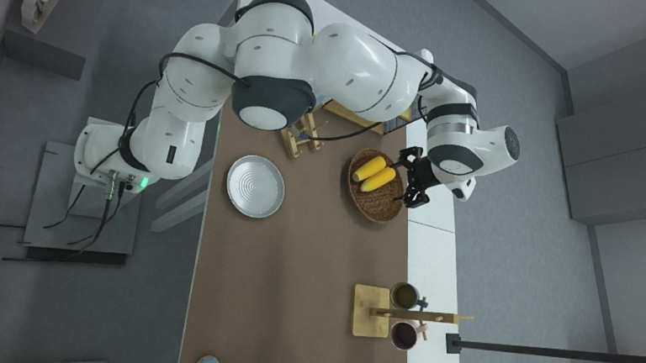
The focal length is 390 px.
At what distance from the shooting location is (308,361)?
45.26 inches

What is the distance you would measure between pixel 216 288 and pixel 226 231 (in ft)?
0.502

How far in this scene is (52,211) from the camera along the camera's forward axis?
1.457 m

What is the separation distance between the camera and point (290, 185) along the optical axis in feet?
4.077

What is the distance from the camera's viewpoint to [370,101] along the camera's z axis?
58.3 centimetres

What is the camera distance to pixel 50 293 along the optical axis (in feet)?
4.654

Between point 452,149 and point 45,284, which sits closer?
point 452,149

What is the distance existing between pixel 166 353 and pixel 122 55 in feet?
4.312

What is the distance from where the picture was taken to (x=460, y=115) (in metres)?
0.748

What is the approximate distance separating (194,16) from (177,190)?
1080mm

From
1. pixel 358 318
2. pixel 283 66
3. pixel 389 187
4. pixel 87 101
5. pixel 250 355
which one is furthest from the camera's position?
pixel 87 101

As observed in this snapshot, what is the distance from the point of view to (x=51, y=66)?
1550mm

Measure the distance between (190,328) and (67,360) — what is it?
775mm

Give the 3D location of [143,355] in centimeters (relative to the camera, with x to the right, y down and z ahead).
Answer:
(-70.8, 68.5, 154.9)

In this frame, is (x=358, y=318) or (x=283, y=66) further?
(x=358, y=318)

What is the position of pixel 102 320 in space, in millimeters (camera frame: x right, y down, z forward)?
(-840, 529, 1494)

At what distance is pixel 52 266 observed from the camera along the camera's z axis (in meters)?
1.442
